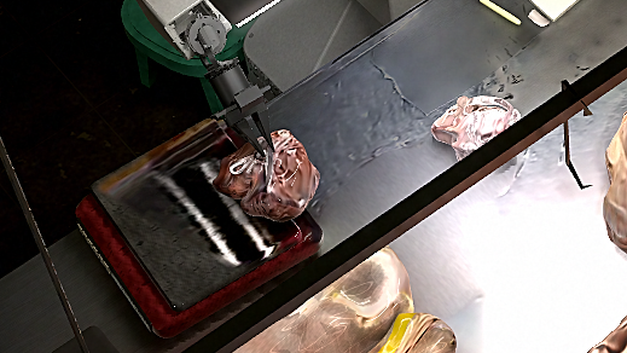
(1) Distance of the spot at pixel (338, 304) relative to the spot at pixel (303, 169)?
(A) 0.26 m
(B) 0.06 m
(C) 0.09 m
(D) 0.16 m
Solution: (A)
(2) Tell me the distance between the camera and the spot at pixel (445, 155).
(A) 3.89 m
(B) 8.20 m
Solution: (A)
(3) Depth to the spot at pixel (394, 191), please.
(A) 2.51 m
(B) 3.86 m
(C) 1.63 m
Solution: (B)
